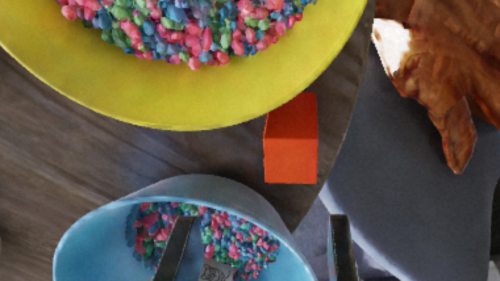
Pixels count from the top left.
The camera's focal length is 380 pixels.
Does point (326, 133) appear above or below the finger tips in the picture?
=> Above.
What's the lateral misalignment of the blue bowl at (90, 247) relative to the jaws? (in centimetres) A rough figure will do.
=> Left: 13 cm.
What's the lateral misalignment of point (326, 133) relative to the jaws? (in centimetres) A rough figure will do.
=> Right: 4 cm.
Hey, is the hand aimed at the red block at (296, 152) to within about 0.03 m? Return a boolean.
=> True
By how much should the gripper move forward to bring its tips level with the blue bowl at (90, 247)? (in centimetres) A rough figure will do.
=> 8 cm.
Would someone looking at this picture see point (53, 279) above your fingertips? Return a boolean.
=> False.
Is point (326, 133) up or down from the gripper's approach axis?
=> Down.
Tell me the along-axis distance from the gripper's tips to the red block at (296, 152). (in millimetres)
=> 61 mm.
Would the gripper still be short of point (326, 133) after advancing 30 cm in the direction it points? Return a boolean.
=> False
